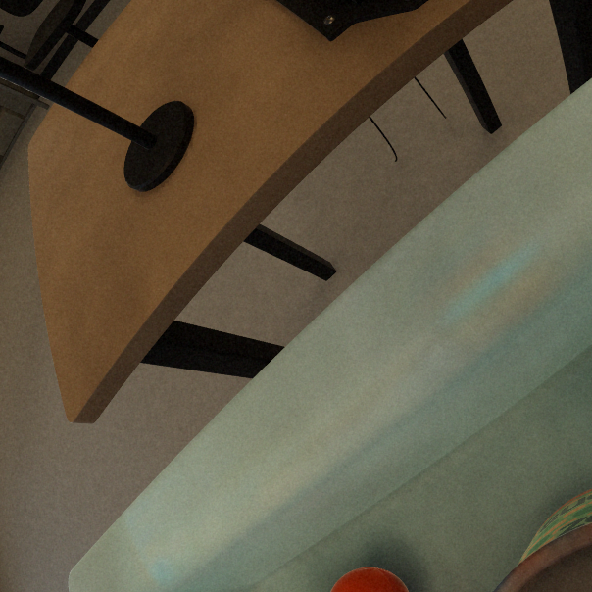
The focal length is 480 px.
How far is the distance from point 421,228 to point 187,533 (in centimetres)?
9.4

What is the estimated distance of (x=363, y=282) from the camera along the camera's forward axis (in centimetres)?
9.7

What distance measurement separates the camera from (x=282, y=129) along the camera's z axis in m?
0.28

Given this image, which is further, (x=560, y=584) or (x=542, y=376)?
(x=542, y=376)

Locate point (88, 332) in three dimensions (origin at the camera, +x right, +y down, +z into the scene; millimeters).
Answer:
(-167, 24, 358)

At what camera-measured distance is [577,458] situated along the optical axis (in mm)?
110

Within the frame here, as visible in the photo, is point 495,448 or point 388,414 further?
point 495,448

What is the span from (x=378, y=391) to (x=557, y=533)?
0.149ft

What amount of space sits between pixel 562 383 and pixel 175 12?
490 mm

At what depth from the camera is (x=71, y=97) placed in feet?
0.93

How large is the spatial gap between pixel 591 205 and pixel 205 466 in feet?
0.34

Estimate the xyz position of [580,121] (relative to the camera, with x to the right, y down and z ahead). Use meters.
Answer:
(0.053, -0.036, 0.077)

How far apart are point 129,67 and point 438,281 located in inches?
18.96

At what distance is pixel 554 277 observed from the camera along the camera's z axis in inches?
2.97

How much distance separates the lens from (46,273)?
43.9cm

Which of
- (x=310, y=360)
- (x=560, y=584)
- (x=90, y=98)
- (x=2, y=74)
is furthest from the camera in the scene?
(x=90, y=98)

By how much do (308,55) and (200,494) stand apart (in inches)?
10.65

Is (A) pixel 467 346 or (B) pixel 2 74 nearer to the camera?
(A) pixel 467 346

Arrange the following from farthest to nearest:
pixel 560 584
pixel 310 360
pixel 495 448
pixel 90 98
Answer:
1. pixel 90 98
2. pixel 495 448
3. pixel 310 360
4. pixel 560 584

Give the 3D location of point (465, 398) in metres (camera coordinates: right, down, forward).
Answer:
(0.036, 0.022, 0.096)

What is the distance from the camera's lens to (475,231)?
3.34 inches

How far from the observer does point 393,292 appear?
0.302 ft

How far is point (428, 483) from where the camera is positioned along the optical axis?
0.13m
